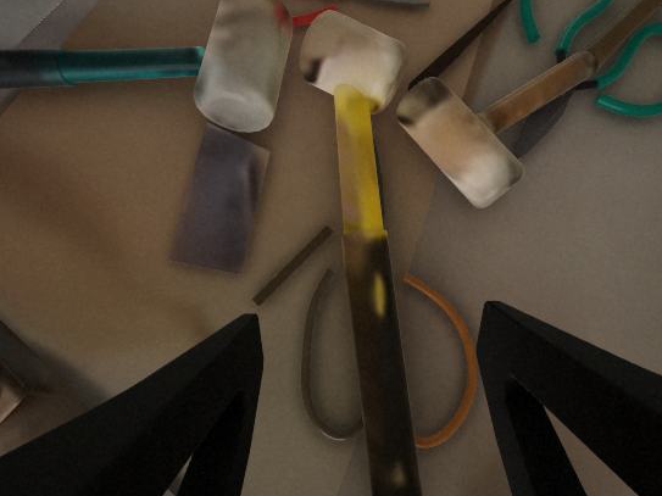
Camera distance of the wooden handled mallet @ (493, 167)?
Roughly 0.22 m from the viewpoint.

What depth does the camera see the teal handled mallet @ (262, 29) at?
Roughly 0.23 m.

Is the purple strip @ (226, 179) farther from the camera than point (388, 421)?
Yes.

